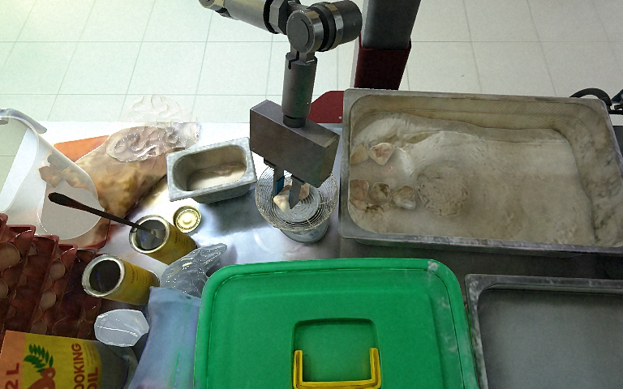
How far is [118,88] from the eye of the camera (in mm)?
1976

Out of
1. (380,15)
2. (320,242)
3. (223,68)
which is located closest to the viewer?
(320,242)

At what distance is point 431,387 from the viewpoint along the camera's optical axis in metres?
0.501

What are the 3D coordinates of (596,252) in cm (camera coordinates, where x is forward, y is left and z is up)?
(58.2, -48.0, -9.8)

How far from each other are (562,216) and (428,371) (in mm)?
421

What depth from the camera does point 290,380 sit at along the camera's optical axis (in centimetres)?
50.7

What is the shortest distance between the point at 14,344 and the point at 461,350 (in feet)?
2.021

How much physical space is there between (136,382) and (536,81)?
89.07 inches

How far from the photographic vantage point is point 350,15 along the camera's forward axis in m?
0.457

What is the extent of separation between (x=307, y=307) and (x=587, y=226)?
0.581m

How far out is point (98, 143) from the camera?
2.782ft

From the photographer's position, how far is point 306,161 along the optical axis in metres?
0.537

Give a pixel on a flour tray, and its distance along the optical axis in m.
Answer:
(590,162), 0.702 m

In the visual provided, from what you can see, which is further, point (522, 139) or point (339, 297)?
point (522, 139)

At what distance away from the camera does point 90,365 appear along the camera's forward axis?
544 mm

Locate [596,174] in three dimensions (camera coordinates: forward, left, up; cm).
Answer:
(68.6, -56.6, 3.9)

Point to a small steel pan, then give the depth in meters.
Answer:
(186, 168), 0.752 meters

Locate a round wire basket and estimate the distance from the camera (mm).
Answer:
[260,211], 675 mm

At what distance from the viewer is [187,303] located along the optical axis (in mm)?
609

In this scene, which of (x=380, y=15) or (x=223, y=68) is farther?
(x=223, y=68)
